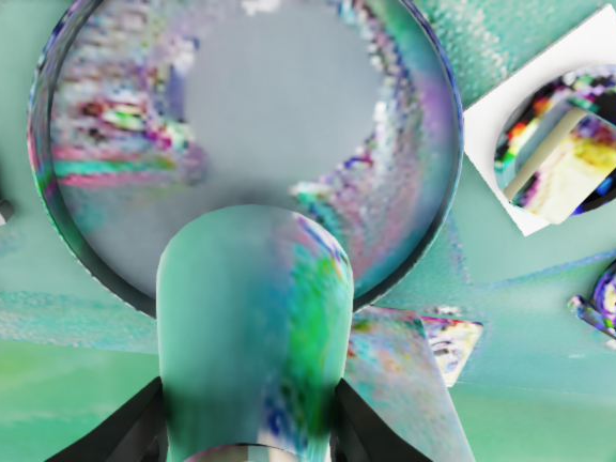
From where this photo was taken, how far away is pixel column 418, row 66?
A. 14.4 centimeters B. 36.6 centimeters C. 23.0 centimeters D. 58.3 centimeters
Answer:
A. 14.4 centimeters
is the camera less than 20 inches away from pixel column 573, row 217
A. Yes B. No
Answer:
A. Yes
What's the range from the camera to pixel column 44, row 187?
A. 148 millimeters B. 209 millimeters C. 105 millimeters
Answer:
A. 148 millimeters
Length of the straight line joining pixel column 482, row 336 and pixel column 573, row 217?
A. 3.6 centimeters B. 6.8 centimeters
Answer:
B. 6.8 centimeters
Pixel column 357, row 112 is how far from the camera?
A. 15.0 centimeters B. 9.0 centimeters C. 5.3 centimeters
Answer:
A. 15.0 centimeters
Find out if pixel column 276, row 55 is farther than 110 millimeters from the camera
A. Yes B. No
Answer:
A. Yes
